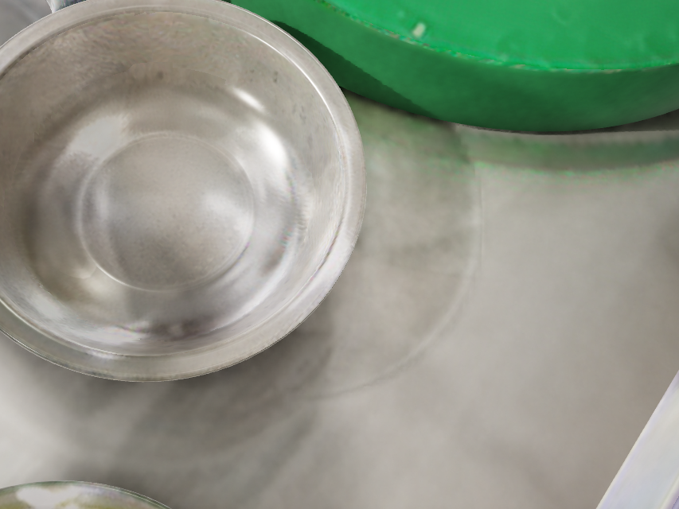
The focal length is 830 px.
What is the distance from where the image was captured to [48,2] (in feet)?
1.430

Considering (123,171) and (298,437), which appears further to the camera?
(123,171)

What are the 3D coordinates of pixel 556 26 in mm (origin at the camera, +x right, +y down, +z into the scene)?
(105, -111, 401)

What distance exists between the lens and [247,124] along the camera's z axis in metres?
0.433

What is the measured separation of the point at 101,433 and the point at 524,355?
0.208m

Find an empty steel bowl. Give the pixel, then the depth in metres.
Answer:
(197, 156), 0.433 metres

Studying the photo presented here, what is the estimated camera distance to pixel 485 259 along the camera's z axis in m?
0.434

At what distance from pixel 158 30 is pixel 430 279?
18.4 centimetres

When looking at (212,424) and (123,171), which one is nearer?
(212,424)

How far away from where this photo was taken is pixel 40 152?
41.3cm

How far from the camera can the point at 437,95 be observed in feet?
1.410

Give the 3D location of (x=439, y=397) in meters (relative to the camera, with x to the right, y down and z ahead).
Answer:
(0.049, 0.070, 0.408)

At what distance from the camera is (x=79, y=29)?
0.399 metres

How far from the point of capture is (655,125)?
0.470m

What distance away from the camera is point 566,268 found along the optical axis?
1.433ft

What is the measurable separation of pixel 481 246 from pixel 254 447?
6.12 inches

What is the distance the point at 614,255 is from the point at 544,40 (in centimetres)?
12.2

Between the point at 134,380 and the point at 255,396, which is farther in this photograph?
the point at 255,396
